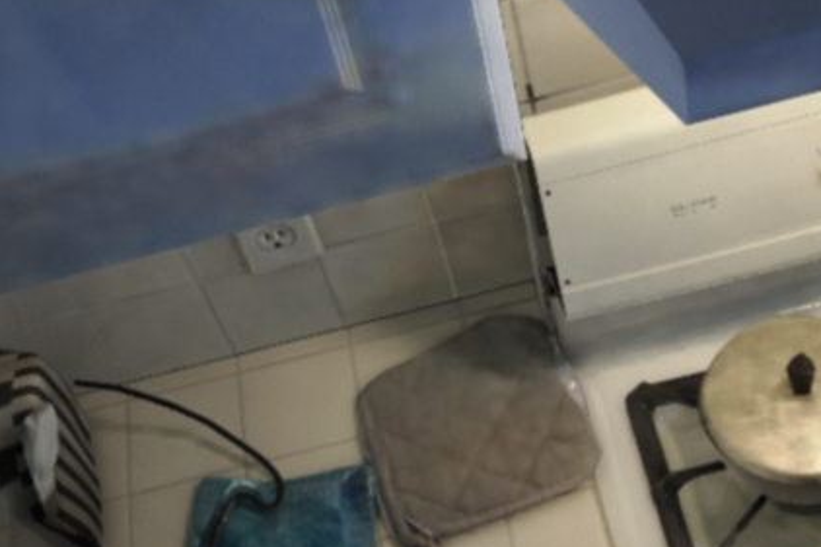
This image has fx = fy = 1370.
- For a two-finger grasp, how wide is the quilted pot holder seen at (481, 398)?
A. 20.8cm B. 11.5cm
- A
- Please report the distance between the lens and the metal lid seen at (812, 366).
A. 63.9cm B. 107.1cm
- B
